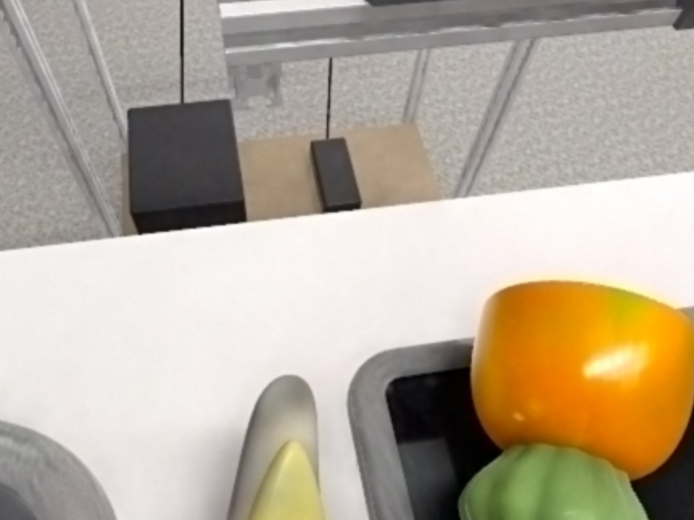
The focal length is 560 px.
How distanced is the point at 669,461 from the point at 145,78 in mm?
1231

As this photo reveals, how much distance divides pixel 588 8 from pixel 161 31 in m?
1.211

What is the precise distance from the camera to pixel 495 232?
155mm

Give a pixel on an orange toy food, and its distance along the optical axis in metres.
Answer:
[599,416], 0.090 metres

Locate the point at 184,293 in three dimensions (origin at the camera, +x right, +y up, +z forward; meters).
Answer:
(-0.041, -0.009, 0.136)

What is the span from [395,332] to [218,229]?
0.054 m

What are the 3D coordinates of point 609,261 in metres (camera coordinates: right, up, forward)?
(0.067, -0.002, 0.153)

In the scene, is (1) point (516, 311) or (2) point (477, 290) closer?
(1) point (516, 311)

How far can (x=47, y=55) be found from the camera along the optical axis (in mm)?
1186

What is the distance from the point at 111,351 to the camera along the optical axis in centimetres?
12.6

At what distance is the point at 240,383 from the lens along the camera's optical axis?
12.4 cm

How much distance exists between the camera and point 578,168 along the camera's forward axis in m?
1.129

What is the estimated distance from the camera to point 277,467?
0.287 ft

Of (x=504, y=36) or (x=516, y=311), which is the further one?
(x=504, y=36)

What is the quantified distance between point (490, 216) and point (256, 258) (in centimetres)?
6.5

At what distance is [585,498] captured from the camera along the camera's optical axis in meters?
0.084

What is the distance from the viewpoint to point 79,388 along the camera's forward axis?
120 millimetres
